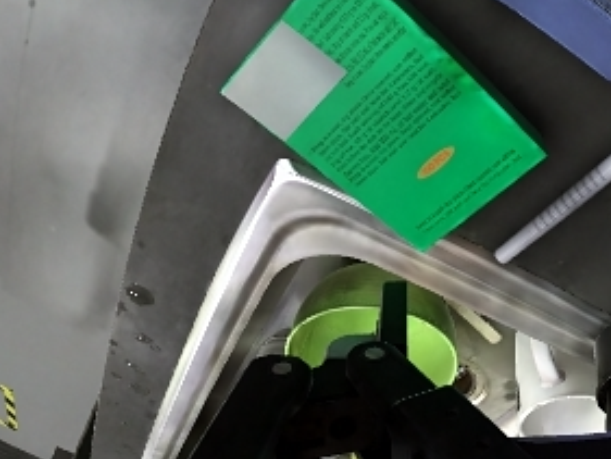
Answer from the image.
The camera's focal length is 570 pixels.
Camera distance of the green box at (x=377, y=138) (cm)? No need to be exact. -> 25cm
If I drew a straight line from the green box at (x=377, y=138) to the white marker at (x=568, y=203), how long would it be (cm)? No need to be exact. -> 10cm
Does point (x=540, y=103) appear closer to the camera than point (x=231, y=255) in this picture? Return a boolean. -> True
